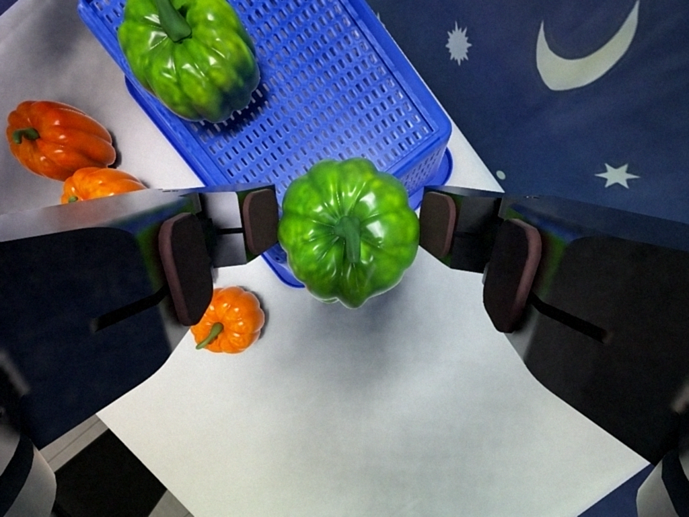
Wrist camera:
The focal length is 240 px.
Q: distance from camera to the green pumpkin at [371, 240] in centimeters?
A: 12.1 cm
Q: Tell me how far into the scene the orange pumpkin at [42, 129] sits, measured from the camera. I need it in centimeters.
A: 25.1 cm
Q: Is the surface at [440, 337] or the surface at [286, 83] the nearer one?
A: the surface at [286, 83]
Q: The blue plastic basket at [382, 47] — depth in centimeters?
A: 20.0 cm
Q: Which one's further back, the surface at [504, 347] or the surface at [376, 136]?
A: the surface at [504, 347]
Q: distance camera the surface at [199, 246]
I need it in centimeters.
A: 7.3 cm
Q: Give the depth of the surface at [133, 33] relative to the camera. I need it in centimeters.
A: 14.7 cm
Q: What's the distance from my viewpoint to the surface at [132, 40] in centimeters?
A: 14.8 cm
